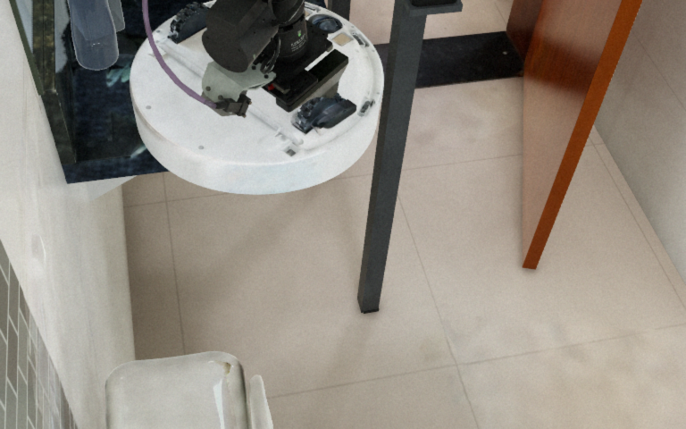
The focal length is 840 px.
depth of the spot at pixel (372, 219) 1.73 m
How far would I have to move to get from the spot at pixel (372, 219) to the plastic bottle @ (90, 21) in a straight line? 0.73 m
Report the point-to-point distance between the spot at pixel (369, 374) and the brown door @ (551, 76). 0.85 m
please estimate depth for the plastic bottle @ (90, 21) 1.20 m
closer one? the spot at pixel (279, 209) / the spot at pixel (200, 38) the spot at pixel (200, 38)
